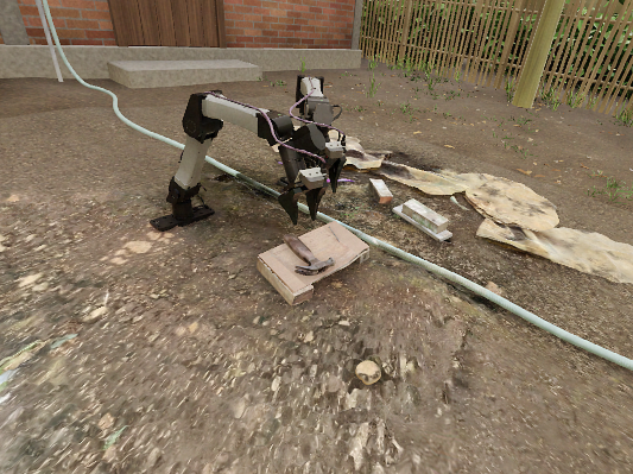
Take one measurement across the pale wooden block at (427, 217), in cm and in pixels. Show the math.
Actual span ≈ 20.1 cm
Opposite edges: (403, 203), (446, 229)
Span in the image = √((446 − 403)² + (229 − 203)²) = 50 px
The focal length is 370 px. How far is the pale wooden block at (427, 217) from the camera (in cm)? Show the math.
Depth = focal length × actual span ÷ span in the image = 370 × 20.1 ÷ 50 = 148.7 cm
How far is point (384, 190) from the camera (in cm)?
163.5
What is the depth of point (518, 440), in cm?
74.4
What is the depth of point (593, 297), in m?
1.226
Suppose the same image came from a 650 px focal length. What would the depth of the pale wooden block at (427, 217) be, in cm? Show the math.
Depth = focal length × actual span ÷ span in the image = 650 × 20.1 ÷ 50 = 261.3 cm
